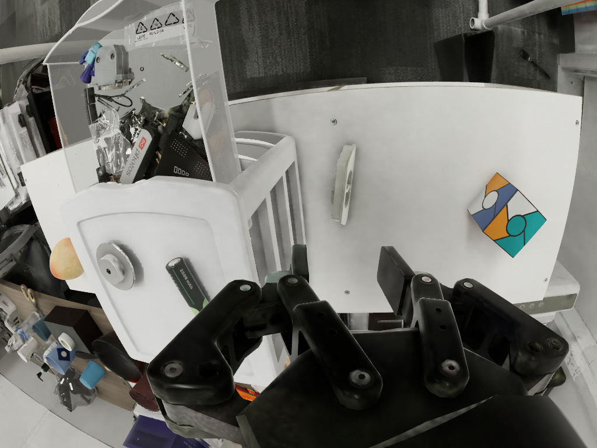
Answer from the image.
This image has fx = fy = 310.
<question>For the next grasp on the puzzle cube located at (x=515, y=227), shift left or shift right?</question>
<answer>right</answer>
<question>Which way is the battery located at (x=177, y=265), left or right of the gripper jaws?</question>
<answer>left</answer>
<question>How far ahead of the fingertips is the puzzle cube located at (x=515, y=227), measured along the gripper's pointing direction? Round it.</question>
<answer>0.09 metres</answer>
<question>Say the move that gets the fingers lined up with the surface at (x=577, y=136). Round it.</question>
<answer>0.31 metres to the right / 0.09 metres up</answer>
